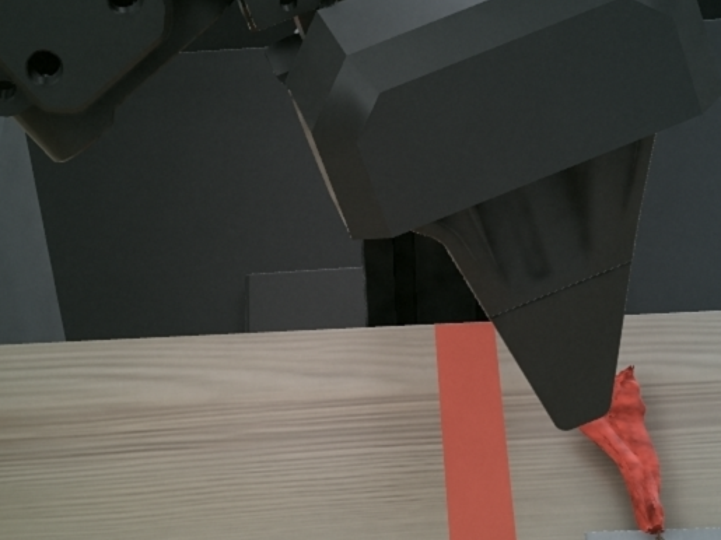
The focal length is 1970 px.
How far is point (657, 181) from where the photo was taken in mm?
1090

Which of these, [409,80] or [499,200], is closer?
[409,80]

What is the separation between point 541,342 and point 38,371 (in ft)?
1.060

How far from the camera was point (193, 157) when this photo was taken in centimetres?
112.3

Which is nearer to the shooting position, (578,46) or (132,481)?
(578,46)

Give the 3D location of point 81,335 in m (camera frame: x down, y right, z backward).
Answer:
(0.033, -0.143, -1.016)

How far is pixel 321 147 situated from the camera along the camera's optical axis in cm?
29.5

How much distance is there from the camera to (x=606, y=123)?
296 millimetres

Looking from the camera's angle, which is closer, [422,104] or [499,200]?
[422,104]

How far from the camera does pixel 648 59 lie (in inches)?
11.55

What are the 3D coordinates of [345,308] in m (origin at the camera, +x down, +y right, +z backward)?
(0.020, -0.008, -1.007)

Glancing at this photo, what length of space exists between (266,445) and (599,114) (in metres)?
0.347

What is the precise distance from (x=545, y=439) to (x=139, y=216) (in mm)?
504

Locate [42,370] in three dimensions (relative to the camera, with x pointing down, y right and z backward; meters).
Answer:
(0.033, -0.106, -0.657)

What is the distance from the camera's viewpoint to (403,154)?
29.2 centimetres

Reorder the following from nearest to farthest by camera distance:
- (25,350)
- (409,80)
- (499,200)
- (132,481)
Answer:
(409,80)
(499,200)
(132,481)
(25,350)

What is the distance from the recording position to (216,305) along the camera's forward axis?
3.373ft

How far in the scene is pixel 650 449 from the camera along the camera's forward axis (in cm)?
60.9

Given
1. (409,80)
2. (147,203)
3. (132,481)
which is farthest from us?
(147,203)

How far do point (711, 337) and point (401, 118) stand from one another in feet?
1.258

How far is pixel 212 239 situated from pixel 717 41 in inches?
13.43

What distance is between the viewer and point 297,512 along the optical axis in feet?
1.984

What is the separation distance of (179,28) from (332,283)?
2.209ft
